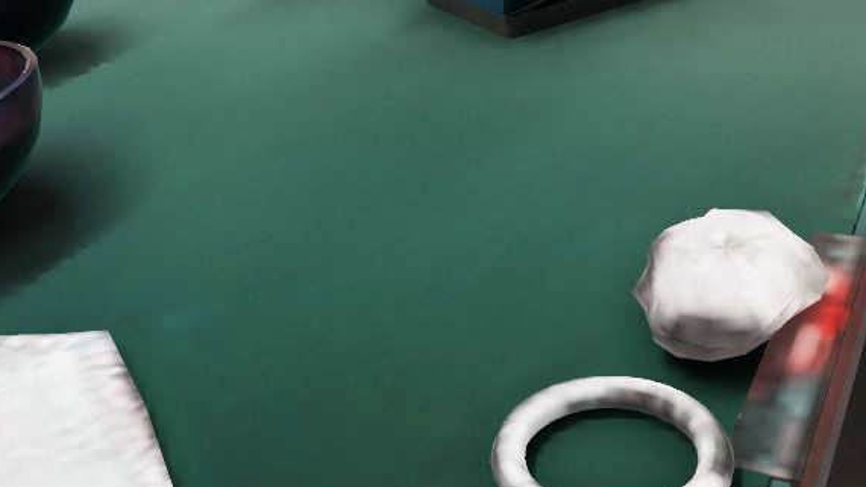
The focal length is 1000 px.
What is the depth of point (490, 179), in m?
0.217
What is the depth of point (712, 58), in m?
0.263
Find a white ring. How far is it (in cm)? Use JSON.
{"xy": [705, 428], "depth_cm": 13.4}
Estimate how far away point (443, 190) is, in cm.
21.5
